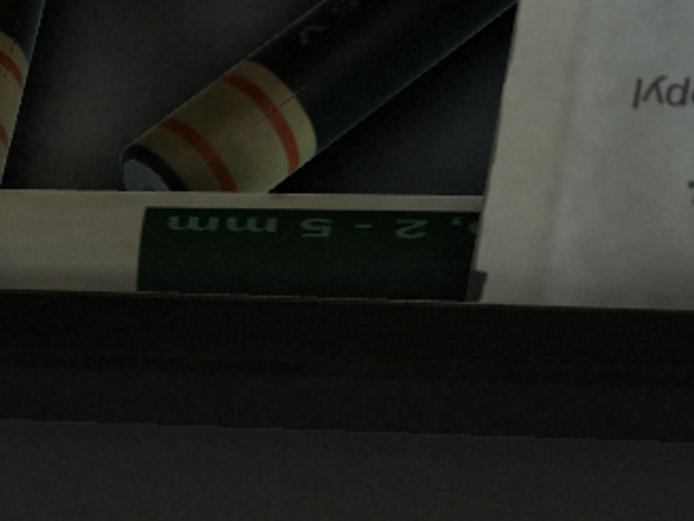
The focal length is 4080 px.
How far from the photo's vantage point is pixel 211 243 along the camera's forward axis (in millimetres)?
322

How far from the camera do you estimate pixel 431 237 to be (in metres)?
0.320

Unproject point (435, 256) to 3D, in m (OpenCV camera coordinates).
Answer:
(0.007, 0.000, 0.319)

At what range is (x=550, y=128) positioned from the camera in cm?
31.7

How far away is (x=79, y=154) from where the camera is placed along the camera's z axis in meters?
0.351

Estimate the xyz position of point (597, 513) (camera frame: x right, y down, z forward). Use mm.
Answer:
(19, 19, 305)

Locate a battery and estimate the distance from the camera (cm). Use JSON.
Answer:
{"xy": [326, 94], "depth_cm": 34.3}

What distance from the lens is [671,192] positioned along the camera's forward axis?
0.314 metres

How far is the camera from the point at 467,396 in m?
0.277

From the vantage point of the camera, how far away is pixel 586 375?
27.4 cm

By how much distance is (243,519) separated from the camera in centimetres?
31.1
